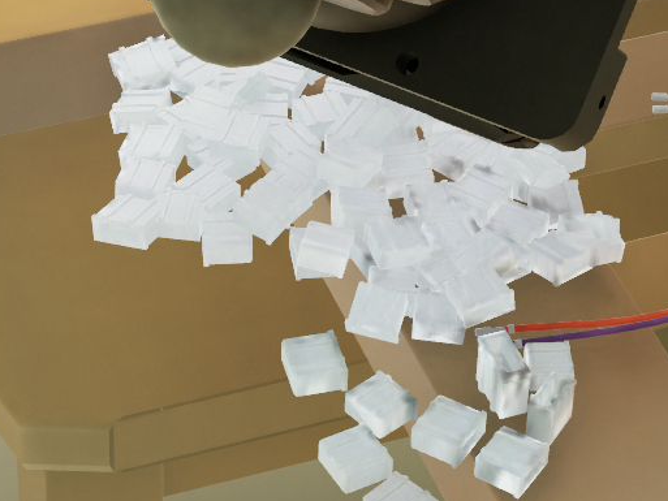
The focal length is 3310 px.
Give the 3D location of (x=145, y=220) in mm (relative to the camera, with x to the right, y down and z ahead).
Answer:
(-35, -6, 614)

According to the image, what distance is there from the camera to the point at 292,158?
631 millimetres

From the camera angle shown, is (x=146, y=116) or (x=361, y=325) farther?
(x=146, y=116)

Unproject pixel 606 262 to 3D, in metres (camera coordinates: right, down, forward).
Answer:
(0.051, 0.002, 0.618)

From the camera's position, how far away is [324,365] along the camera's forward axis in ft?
1.93

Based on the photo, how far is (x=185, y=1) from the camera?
445 mm

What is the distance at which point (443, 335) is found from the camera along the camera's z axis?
0.60m

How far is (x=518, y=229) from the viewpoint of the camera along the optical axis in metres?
0.62

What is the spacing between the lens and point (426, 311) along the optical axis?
23.60 inches

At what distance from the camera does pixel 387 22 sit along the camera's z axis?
21.48 inches

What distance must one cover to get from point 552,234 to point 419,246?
0.03 meters

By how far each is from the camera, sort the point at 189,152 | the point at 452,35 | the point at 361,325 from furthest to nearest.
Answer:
the point at 189,152
the point at 361,325
the point at 452,35

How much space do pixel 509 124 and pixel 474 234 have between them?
7.3 cm

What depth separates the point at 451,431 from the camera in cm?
57.6

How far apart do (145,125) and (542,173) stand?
7.7 cm

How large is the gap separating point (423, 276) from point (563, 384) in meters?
0.04

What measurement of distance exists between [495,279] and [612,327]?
23 mm

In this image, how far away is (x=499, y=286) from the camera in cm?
59.9

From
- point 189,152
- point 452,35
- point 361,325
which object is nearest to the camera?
point 452,35

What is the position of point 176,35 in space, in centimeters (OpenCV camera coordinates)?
(-2.1, -2.9, 45.0)

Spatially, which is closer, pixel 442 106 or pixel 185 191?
pixel 442 106

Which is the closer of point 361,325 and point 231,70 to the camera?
point 361,325
